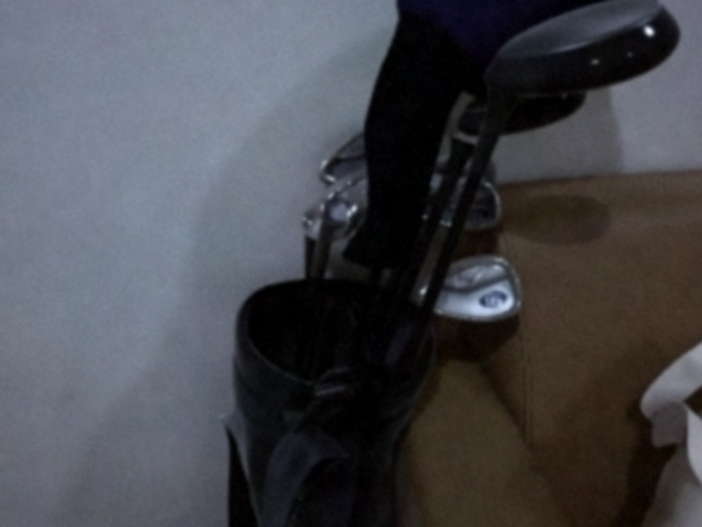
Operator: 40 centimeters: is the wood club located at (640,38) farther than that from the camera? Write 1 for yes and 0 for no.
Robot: 0
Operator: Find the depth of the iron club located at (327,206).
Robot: 33.5 centimeters.
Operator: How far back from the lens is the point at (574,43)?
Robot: 20.0 centimeters.
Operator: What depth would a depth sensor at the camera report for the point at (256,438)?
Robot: 34.5 centimeters.
